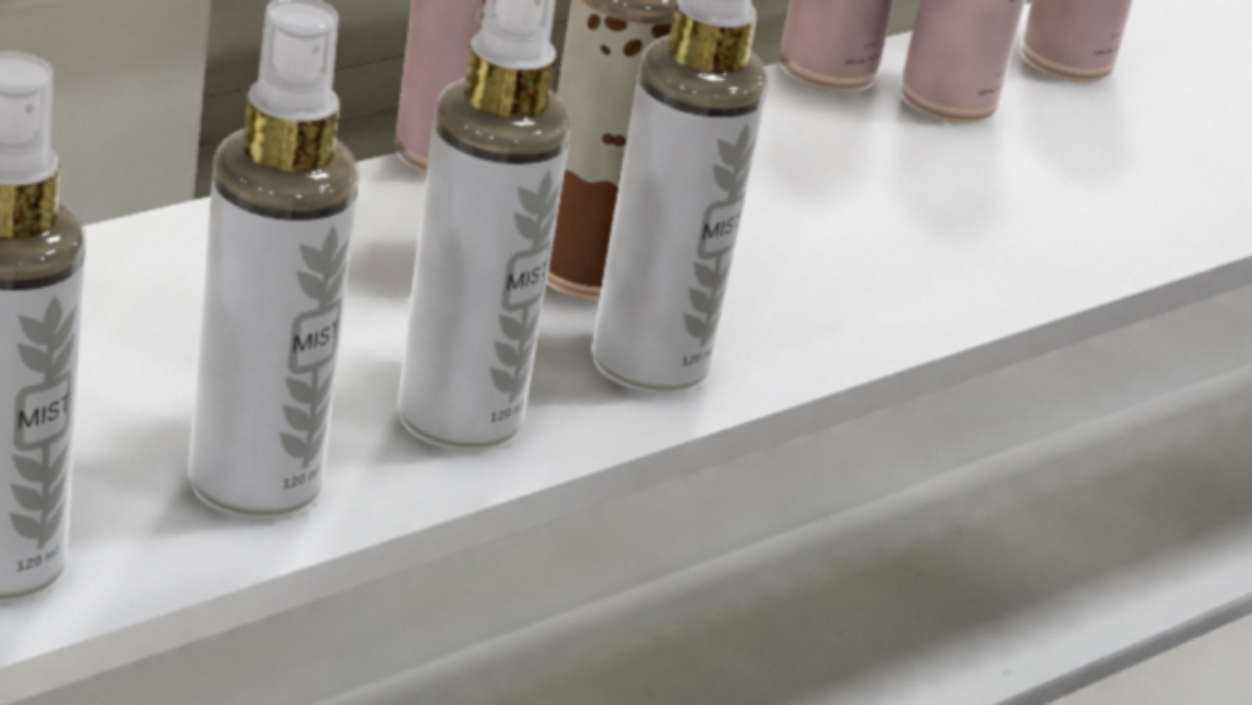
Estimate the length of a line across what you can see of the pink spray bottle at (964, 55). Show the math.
Actual size: about 4.1 cm
Edges: (909, 43), (1008, 66)
Apparent size = sqrt((1008 - 909)^2 + (66 - 43)^2) = 102 px
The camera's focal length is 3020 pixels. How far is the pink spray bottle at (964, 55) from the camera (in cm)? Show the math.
Distance = focal length * actual size / apparent size = 3020 * 4.1 / 102 = 121.4 cm
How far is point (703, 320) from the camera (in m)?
1.014
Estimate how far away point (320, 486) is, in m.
0.941
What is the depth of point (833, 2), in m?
1.210
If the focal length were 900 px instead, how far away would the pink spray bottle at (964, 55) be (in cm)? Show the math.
Distance = focal length * actual size / apparent size = 900 * 4.1 / 102 = 36.2 cm
